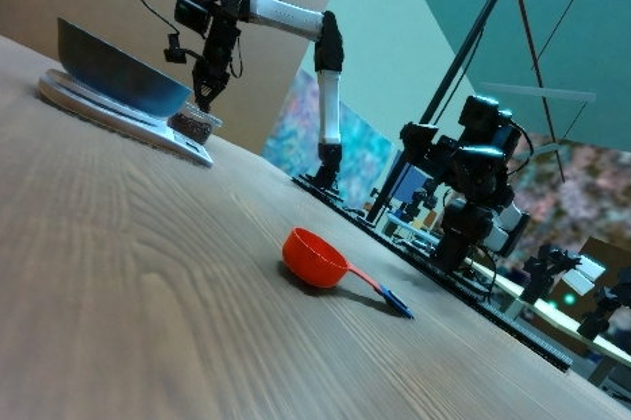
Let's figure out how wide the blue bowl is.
I'd say 2.7 in.
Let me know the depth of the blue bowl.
Its depth is about 15.6 in.
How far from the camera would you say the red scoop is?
The red scoop sits about 9.1 in away.
